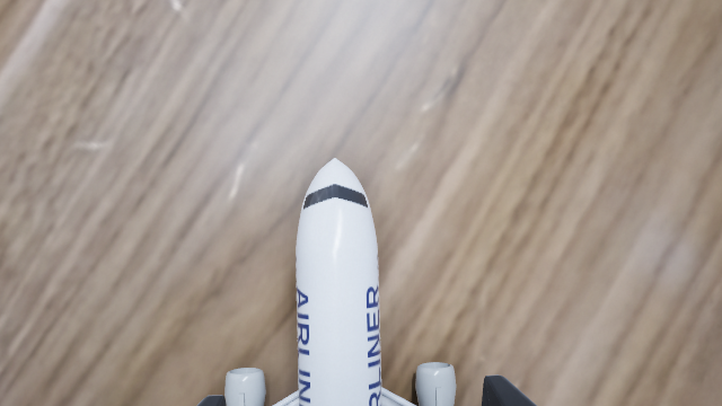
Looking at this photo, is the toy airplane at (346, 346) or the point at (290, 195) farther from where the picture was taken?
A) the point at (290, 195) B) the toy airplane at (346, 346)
A) the point at (290, 195)
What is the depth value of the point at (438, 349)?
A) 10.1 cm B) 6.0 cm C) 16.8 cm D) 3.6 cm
C) 16.8 cm
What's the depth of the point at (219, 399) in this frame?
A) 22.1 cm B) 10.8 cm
B) 10.8 cm
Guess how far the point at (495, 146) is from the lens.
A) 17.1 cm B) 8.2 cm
A) 17.1 cm
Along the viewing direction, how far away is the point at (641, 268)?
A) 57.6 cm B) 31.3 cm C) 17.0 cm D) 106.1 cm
C) 17.0 cm
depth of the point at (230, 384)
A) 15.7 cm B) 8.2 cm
A) 15.7 cm
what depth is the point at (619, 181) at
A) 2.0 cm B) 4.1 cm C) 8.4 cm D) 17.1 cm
D) 17.1 cm
